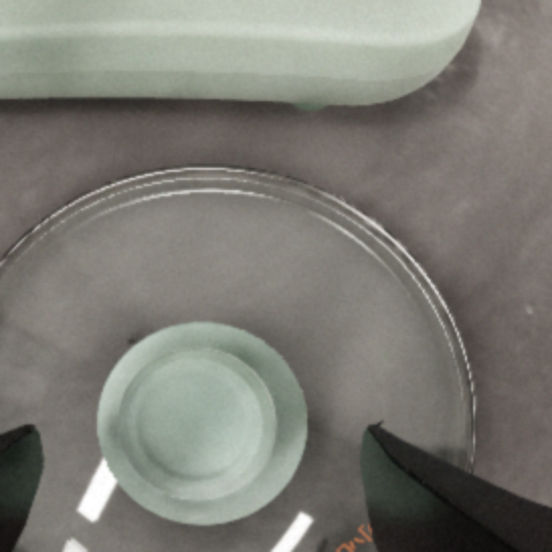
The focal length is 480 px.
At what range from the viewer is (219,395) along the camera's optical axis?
3.42 inches

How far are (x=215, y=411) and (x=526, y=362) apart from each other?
0.374 feet

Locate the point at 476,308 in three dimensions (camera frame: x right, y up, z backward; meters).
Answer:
(0.067, -0.012, -0.152)

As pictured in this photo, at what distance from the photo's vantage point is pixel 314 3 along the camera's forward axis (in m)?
0.113

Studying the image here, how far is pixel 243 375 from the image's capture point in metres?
0.089

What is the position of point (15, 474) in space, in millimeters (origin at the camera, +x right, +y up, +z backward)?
(-42, -35, -69)

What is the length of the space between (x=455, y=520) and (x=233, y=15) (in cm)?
11.6

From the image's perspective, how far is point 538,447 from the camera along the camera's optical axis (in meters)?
0.139

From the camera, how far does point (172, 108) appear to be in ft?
0.539

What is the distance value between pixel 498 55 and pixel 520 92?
2.2 cm

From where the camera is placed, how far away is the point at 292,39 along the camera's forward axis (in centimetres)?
11.1

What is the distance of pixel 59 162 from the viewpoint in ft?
0.503

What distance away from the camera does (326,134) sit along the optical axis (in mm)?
167

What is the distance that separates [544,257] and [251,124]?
0.119 meters

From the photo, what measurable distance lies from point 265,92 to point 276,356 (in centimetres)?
7.4

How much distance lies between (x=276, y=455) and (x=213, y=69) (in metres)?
0.099

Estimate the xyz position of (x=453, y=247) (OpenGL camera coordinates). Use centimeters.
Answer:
(6.1, 0.8, -15.8)

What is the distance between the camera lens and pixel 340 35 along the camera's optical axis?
0.363 ft
